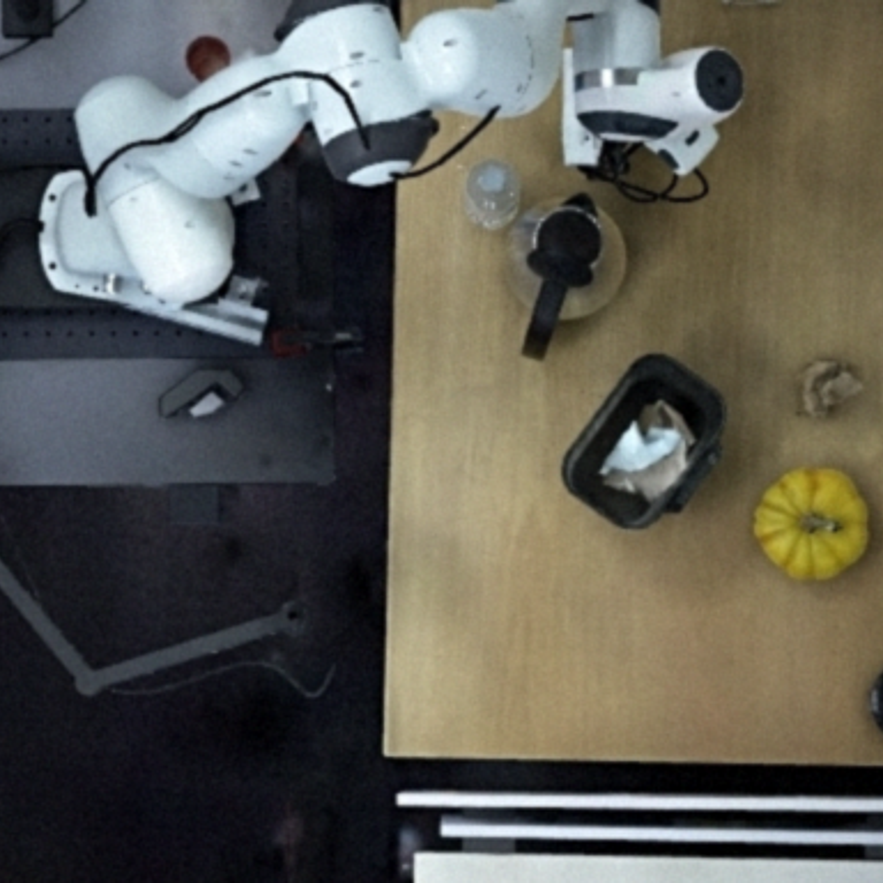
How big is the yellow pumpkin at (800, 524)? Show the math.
Real size ≈ 12.8 cm
Edges: (754, 524), (866, 524)
Size in the image = 866 - 754 = 112 px
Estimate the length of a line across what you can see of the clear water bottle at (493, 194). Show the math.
Real size ≈ 6.2 cm
Edges: (465, 194), (519, 194)
Size in the image = 519 - 465 = 54 px
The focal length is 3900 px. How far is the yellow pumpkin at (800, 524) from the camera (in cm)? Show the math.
Depth = focal length × real size / size in the image = 3900 × 12.8 / 112 = 445.7 cm
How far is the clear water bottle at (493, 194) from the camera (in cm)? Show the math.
Depth = focal length × real size / size in the image = 3900 × 6.2 / 54 = 447.8 cm
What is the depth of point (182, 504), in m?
5.21
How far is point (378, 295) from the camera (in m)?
5.33
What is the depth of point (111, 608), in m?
5.29
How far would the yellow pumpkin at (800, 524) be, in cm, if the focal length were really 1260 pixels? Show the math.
Depth = focal length × real size / size in the image = 1260 × 12.8 / 112 = 144.0 cm
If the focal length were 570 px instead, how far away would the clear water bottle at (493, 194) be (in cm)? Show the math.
Depth = focal length × real size / size in the image = 570 × 6.2 / 54 = 65.4 cm
